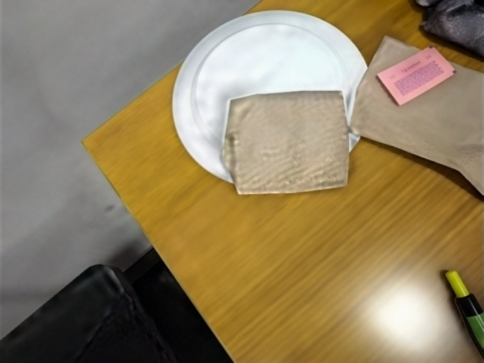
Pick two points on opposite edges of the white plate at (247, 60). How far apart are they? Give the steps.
True size: about 19.0 cm
Edges: (172, 116), (366, 65)
Size in pixels = sqrt((366 - 172)^2 + (116 - 65)^2) = 201 px
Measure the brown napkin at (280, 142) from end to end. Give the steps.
True size: about 10.7 cm
Edges: (223, 145), (349, 139)
Size in pixels = sqrt((349 - 223)^2 + (145 - 139)^2) = 126 px
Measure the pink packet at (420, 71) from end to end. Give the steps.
True size: about 5.9 cm
Edges: (388, 90), (444, 58)
Size in pixels = sqrt((444 - 388)^2 + (90 - 58)^2) = 64 px
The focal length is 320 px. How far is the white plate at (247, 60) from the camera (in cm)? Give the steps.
Depth = focal length * true size / size in pixels = 320 * 19.0 / 201 = 30.2 cm
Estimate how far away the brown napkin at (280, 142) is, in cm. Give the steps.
Depth = focal length * true size / size in pixels = 320 * 10.7 / 126 = 27.2 cm
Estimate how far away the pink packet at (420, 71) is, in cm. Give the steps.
Depth = focal length * true size / size in pixels = 320 * 5.9 / 64 = 29.5 cm
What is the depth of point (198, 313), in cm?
101.0
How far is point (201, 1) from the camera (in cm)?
39.8
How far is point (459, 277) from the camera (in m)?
0.234
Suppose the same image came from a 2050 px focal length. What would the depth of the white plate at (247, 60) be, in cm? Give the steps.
Depth = focal length * true size / size in pixels = 2050 * 19.0 / 201 = 193.8 cm
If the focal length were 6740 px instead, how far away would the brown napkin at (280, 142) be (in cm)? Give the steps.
Depth = focal length * true size / size in pixels = 6740 * 10.7 / 126 = 572.4 cm
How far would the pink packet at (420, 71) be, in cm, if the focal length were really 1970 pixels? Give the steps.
Depth = focal length * true size / size in pixels = 1970 * 5.9 / 64 = 181.6 cm
